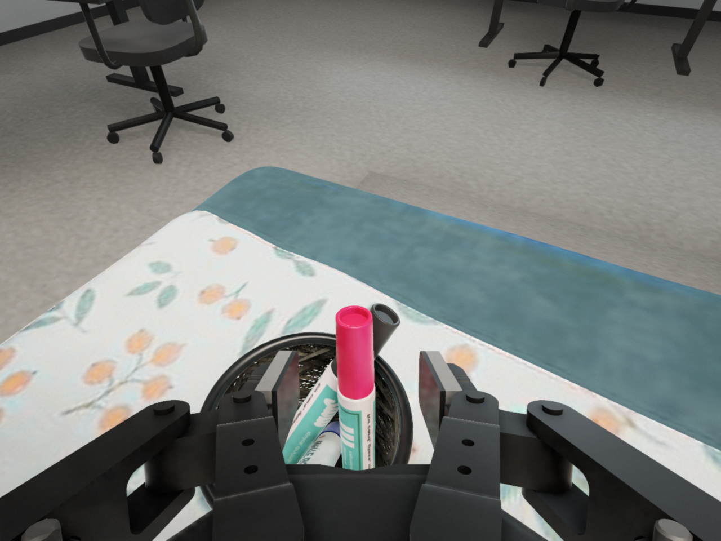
(1) How far away from the viewer does pixel column 302, row 472 sit?
A) 14.9 cm
B) 2.5 cm
C) 8.2 cm
D) 4.6 cm
Solution: C
(2) So is the white teal marker at column 354, row 439 further from the camera than 9 cm, would you say?
A) Yes
B) No
Solution: A
(3) Next, the distance between pixel column 302, row 472 and the white teal marker at column 354, row 439.
A) 44.4 cm
B) 10.2 cm
C) 92.9 cm
D) 21.2 cm
Solution: B
(4) Quick one: depth of pixel column 430, row 391?
A) 25.7 cm
B) 6.7 cm
C) 13.1 cm
Solution: C
(5) Say how far pixel column 464, row 434 is from pixel column 546, row 383.
A) 23.6 cm
B) 41.3 cm
Solution: A
